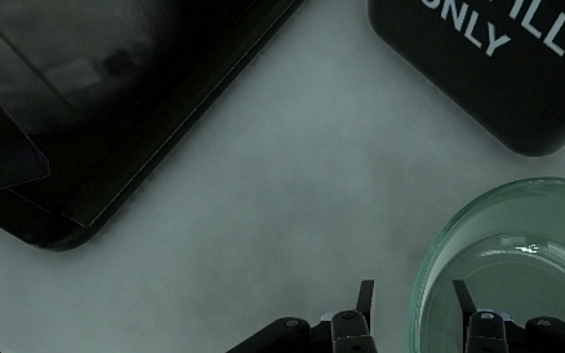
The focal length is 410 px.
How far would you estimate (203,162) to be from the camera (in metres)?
0.272

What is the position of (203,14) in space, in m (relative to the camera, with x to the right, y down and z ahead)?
(-0.043, -0.107, 0.304)

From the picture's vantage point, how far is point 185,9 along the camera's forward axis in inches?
10.67

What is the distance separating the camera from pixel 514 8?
0.166 meters

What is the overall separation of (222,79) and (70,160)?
3.67 inches

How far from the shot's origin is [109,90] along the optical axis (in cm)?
25.6

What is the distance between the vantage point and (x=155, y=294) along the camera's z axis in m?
0.243

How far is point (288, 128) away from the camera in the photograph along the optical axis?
27.5cm

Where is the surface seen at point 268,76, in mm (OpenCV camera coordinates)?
(-2, -67, 294)

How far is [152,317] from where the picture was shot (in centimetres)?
23.8

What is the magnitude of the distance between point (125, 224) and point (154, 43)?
101 mm

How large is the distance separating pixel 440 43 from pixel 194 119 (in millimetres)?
155

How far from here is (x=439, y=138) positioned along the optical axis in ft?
0.847

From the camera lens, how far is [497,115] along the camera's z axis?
0.220m

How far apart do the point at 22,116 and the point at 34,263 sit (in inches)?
2.99

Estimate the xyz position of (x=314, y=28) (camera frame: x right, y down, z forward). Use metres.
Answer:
(0.030, -0.107, 0.307)
